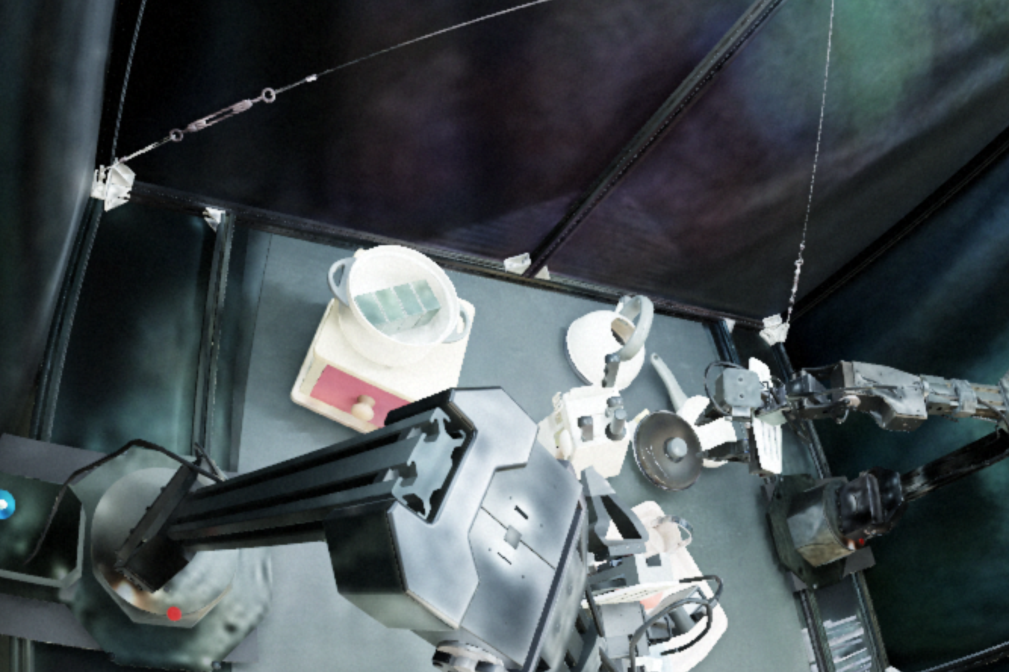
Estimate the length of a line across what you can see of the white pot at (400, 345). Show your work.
Real size ~ 12.0 cm
Opposite edges: (368, 249), (423, 358)
Apparent size = sqrt((423 - 368)**2 + (358 - 249)**2) = 122 px
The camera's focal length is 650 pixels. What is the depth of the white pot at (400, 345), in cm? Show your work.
Depth = focal length * real size / apparent size = 650 * 12.0 / 122 = 63.9 cm
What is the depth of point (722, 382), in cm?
70.3
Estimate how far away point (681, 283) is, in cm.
108.6
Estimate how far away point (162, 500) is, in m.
0.395
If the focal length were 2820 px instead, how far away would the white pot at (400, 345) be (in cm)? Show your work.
Depth = focal length * real size / apparent size = 2820 * 12.0 / 122 = 277.4 cm
